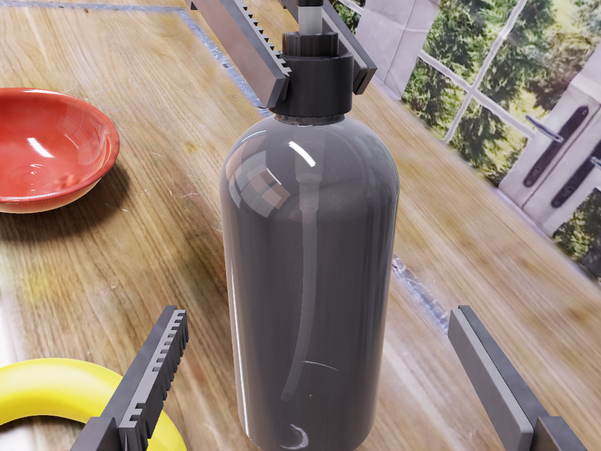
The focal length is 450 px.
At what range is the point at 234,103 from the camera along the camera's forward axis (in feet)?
2.125

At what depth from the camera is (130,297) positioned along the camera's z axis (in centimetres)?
39.8

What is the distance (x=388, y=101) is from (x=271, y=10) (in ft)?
1.075

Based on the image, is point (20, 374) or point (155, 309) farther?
point (155, 309)

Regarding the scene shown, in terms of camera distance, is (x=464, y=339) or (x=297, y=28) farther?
(x=297, y=28)

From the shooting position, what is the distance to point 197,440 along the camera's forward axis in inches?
13.14

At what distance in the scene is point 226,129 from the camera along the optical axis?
1.970ft

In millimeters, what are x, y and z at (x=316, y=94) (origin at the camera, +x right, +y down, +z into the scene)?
(5, -43, 148)

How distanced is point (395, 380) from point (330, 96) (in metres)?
0.330

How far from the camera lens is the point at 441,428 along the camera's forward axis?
393 mm

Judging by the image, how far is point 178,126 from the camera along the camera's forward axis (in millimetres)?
577

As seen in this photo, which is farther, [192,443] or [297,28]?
[297,28]

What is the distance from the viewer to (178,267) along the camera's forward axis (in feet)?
1.419

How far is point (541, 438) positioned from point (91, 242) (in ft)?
1.339

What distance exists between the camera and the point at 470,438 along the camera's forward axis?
39.5 cm

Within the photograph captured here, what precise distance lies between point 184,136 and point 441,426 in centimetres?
42.7

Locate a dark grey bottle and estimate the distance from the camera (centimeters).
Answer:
[327, 175], 14.6 centimeters

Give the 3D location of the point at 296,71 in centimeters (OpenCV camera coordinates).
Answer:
(-0.1, -4.9, 14.6)
